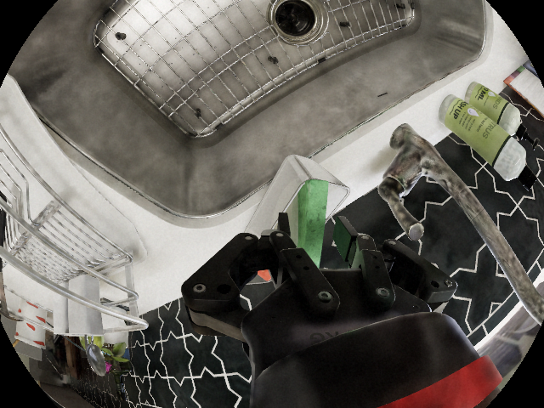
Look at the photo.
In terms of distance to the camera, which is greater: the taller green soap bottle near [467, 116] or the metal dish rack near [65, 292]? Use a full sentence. Of the taller green soap bottle near [467, 116] and the metal dish rack near [65, 292], the one with the larger depth is the taller green soap bottle.
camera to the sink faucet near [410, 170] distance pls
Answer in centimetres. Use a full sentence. The z-distance from the camera to the sink faucet near [410, 170] is 21.8 centimetres.
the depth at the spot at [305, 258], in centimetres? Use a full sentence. Relative to the camera, the spot at [305, 258] sits at a depth of 9.0 centimetres.
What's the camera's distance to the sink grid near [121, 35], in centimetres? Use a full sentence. The sink grid near [121, 35] has a depth from the camera of 19.3 centimetres.
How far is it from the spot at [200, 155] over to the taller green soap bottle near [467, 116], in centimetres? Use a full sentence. Going straight from the spot at [200, 155] to the taller green soap bottle near [467, 116] covers 50.1 centimetres.
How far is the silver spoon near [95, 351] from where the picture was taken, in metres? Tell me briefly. The silver spoon near [95, 351] sits 0.191 metres from the camera.
